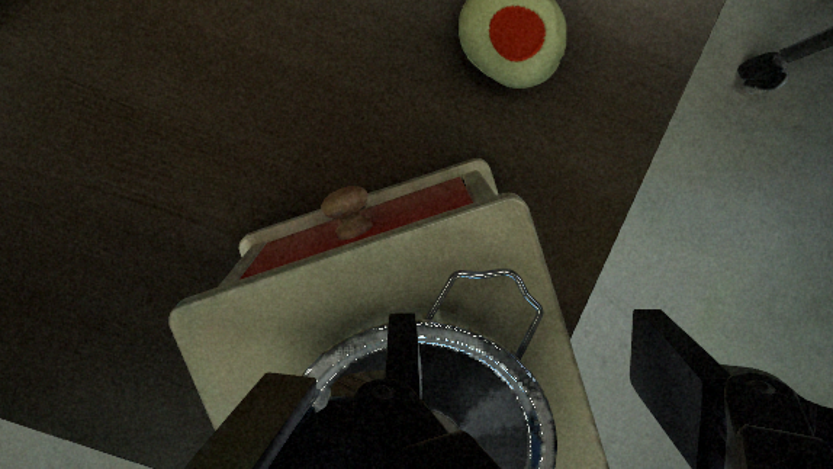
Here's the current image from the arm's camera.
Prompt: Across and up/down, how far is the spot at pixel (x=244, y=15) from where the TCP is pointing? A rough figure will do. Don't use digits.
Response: Twelve centimetres left / ten centimetres up.

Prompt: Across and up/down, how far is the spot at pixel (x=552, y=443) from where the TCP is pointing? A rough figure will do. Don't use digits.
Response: Two centimetres right / six centimetres down.

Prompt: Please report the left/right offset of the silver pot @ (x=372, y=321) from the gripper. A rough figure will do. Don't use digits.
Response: Four centimetres left.

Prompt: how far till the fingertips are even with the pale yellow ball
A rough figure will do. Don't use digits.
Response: Fourteen centimetres.

